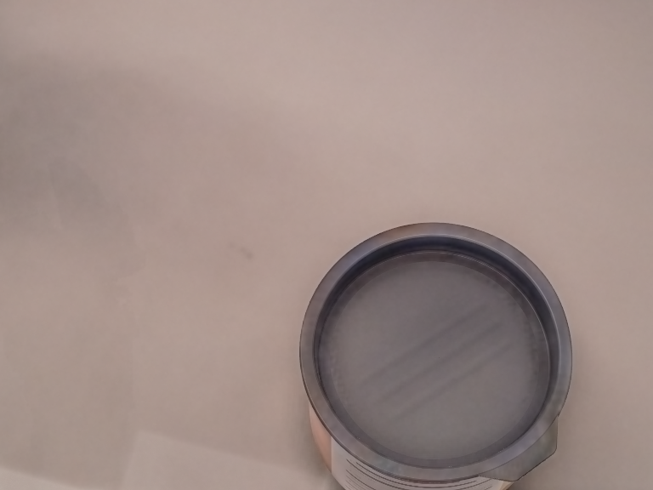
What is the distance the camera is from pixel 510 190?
0.41m

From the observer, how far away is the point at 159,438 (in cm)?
37.8

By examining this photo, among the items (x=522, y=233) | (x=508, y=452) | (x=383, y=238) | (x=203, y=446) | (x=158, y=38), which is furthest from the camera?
(x=158, y=38)

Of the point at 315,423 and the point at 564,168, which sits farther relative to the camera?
the point at 564,168

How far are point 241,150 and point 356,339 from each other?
0.10 meters

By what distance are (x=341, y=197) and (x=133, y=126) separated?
0.07 metres

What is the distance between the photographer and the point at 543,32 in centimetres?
42.9

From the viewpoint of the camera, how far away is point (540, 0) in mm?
434

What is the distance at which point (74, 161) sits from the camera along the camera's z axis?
16.21 inches

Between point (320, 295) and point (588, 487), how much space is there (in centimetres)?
10.2

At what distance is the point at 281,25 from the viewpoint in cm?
43.0

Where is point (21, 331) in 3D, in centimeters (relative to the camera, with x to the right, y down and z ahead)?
(-9.0, 2.5, 39.1)

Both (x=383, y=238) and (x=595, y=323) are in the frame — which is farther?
(x=595, y=323)

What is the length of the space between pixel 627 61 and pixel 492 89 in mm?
45

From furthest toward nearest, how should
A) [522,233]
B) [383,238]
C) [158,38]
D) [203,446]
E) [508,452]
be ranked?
[158,38], [522,233], [203,446], [383,238], [508,452]

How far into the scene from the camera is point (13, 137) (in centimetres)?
41.5

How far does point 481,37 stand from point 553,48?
0.02 m

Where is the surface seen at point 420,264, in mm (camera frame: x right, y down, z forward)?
(25, 5, 345)

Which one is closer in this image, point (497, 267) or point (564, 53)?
point (497, 267)

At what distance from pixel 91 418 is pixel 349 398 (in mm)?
89

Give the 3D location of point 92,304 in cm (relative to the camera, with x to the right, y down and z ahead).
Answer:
(-7.0, 1.8, 39.4)

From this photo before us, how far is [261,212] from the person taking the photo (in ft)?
1.33

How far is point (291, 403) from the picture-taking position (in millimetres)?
382
